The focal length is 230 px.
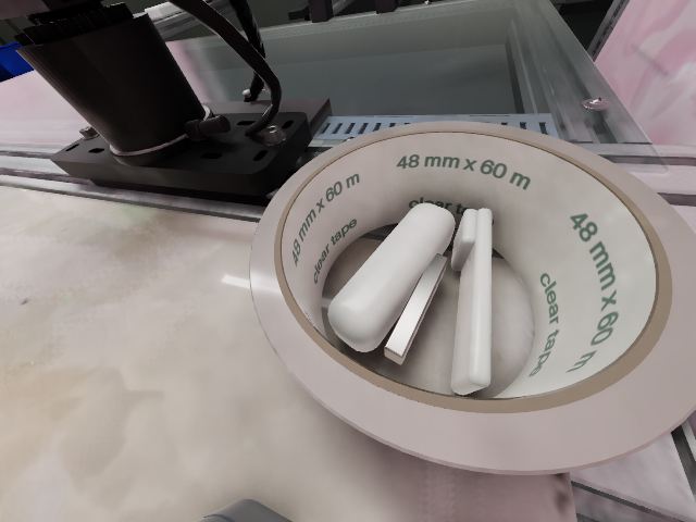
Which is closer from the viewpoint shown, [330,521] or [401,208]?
[330,521]

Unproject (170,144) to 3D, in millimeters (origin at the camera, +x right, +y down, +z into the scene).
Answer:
(-110, -73, 142)

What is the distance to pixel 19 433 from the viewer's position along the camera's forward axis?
0.272 ft

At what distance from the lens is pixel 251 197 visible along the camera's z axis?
14.7 cm

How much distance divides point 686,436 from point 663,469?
4.7cm

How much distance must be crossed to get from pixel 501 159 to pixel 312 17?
0.560 metres

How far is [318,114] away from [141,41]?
0.108m

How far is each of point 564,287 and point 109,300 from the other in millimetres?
186

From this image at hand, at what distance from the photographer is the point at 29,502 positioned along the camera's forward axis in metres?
0.070

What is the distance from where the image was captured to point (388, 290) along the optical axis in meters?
0.070

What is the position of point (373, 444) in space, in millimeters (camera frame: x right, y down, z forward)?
(7, 53, 66)

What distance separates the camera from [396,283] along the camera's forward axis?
0.235 ft

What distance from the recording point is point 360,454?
6.5 centimetres

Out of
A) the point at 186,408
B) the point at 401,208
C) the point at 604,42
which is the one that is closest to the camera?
the point at 186,408

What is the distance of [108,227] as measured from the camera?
0.486 feet

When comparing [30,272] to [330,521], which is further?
[30,272]

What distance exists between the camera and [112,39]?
109mm

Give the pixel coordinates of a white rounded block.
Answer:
[377,288]
